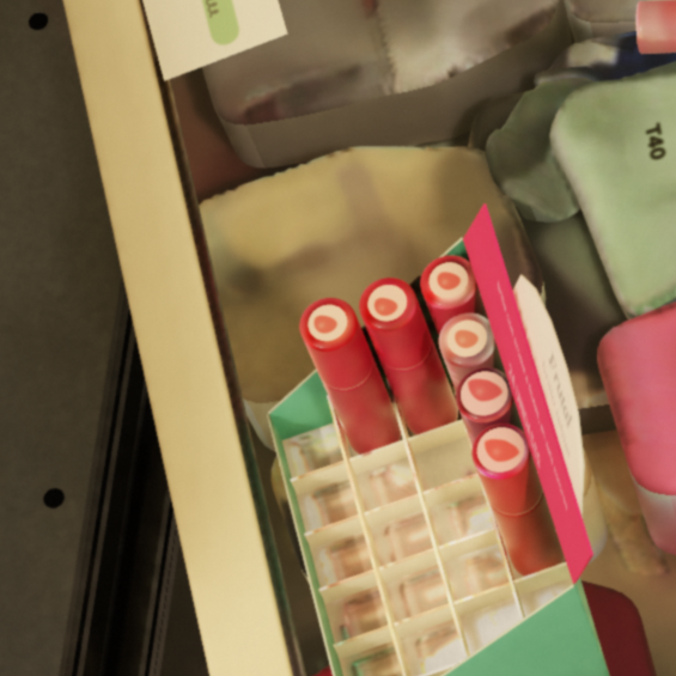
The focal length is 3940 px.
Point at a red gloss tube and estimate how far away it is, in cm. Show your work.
Pixel: (426, 407)
Opposite edges: (396, 398), (447, 379)
Size in pixels = √((447 − 396)² + (398 − 379)²) = 54 px
Actual size ≈ 1.7 cm
Distance from the camera = focal length × actual size ÷ size in pixels = 3940 × 1.7 ÷ 54 = 124.0 cm
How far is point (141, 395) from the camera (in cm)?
193.7
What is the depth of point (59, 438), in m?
1.785
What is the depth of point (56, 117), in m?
1.853
